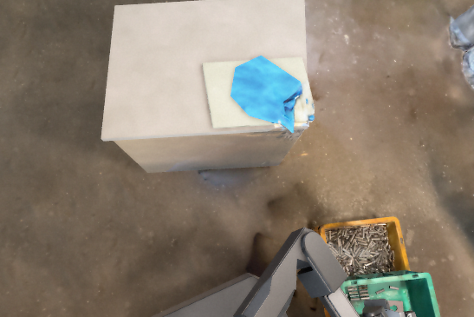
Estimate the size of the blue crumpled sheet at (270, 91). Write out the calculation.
Real size ≈ 19.5 cm
Edges: (233, 77), (295, 101)
Size in pixels = √((295 - 233)² + (101 - 77)²) = 66 px
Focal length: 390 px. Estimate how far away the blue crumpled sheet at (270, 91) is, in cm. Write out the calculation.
Distance = focal length × real size / size in pixels = 390 × 19.5 / 66 = 115.2 cm
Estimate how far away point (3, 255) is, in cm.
167.7
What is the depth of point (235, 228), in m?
1.686
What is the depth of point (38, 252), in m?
1.678
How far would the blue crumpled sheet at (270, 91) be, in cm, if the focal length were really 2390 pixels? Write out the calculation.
Distance = focal length × real size / size in pixels = 2390 × 19.5 / 66 = 706.1 cm
